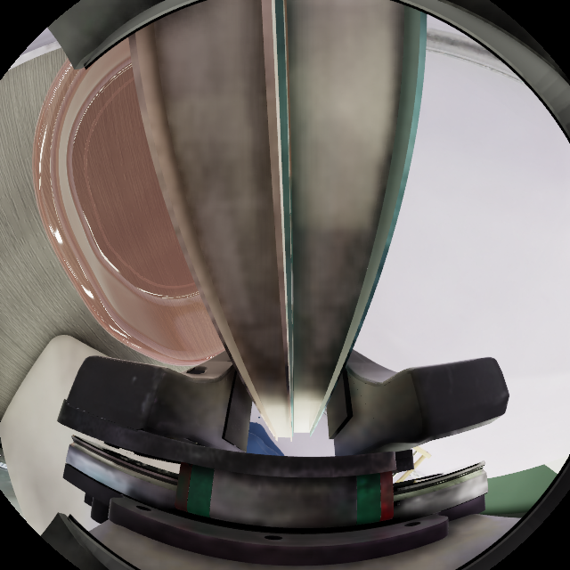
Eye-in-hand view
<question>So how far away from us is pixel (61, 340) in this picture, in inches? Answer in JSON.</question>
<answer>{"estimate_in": 8}</answer>
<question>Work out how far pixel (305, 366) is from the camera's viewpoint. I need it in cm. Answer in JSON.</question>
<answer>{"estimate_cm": 9}</answer>
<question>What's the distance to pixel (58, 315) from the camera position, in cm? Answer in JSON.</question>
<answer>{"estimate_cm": 21}</answer>
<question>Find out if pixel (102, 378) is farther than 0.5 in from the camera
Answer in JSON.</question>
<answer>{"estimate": true}</answer>
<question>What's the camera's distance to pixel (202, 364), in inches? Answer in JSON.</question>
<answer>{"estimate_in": 3}</answer>
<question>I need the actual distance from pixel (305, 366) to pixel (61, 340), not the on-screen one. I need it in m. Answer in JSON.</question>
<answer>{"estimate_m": 0.32}</answer>
